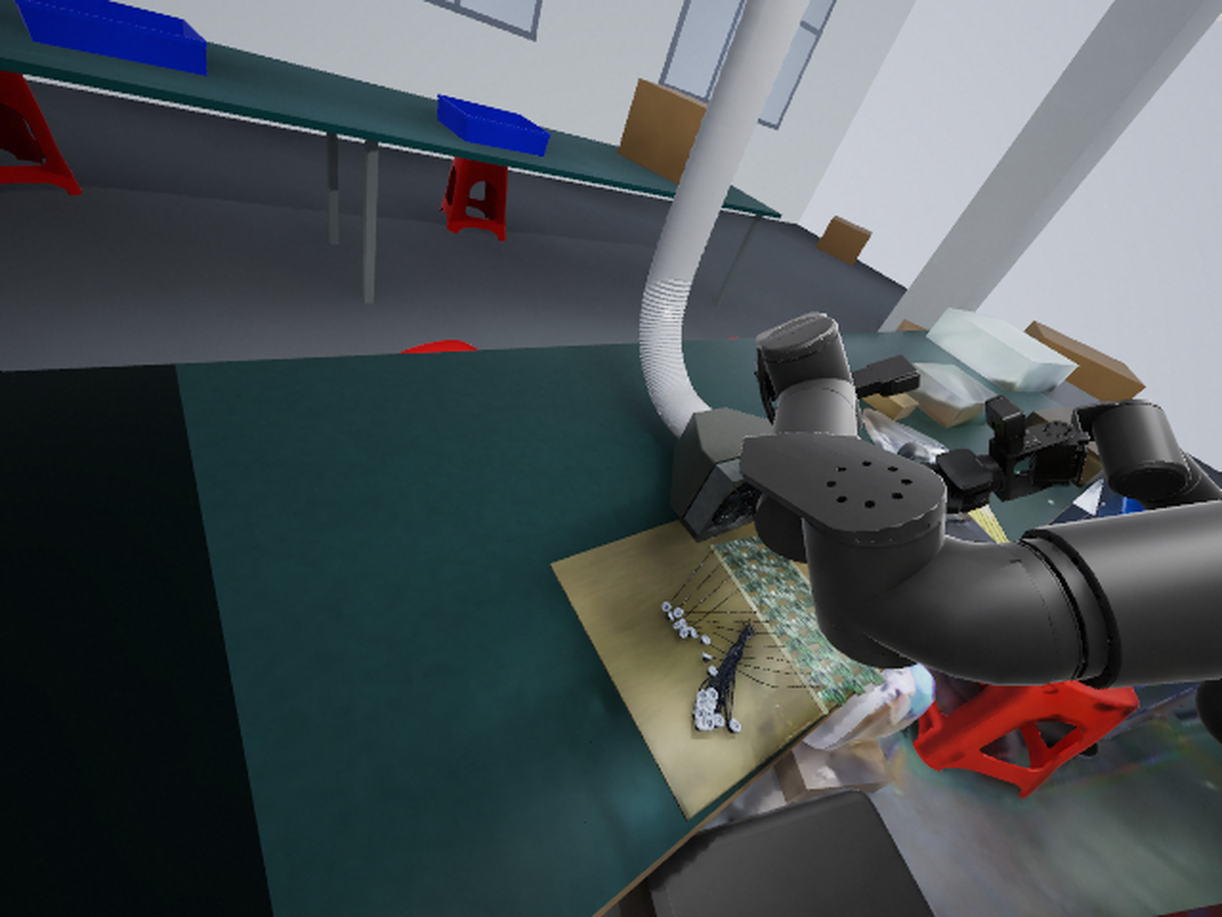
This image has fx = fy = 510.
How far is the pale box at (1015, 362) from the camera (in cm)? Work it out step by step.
Actual size ≈ 58.3 cm
Edge pixels: (940, 317), (1057, 387)
Size in the image = √((1057 − 940)² + (387 − 317)²) = 136 px
Distance = focal length × actual size / size in the image = 510 × 58.3 / 136 = 218.6 cm
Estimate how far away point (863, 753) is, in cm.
137.5
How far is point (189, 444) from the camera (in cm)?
65.5
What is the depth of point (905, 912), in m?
0.963
